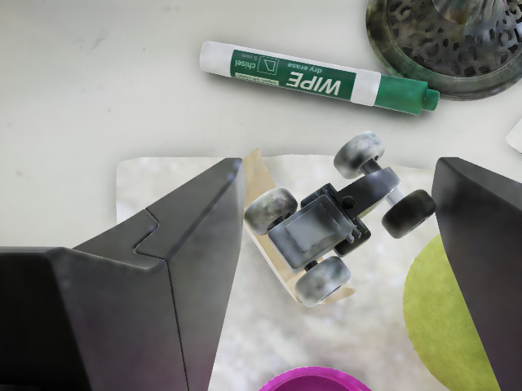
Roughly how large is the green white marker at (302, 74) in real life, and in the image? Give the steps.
Physical span: about 9.2 cm
Opposite edges: (200, 54), (378, 89)
Span in the image = sqrt((378 - 200)^2 + (89 - 54)^2) = 181 px
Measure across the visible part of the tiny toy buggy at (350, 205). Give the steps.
Physical span: about 3.2 cm
Opposite edges: (279, 256), (395, 174)
Span in the image = sqrt((395 - 279)^2 + (256 - 174)^2) = 142 px
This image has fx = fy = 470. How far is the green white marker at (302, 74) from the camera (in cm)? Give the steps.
Distance from the camera = focal length * physical span / span in the image = 470 * 9.2 / 181 = 23.9 cm
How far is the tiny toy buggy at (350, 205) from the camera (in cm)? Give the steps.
Distance from the camera = focal length * physical span / span in the image = 470 * 3.2 / 142 = 10.6 cm
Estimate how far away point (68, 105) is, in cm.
25.7
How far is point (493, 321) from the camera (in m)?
0.08
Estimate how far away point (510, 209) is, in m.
0.07
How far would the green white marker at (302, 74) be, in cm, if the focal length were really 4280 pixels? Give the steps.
Distance from the camera = focal length * physical span / span in the image = 4280 * 9.2 / 181 = 217.5 cm
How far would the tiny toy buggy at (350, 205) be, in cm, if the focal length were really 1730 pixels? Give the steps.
Distance from the camera = focal length * physical span / span in the image = 1730 * 3.2 / 142 = 39.0 cm
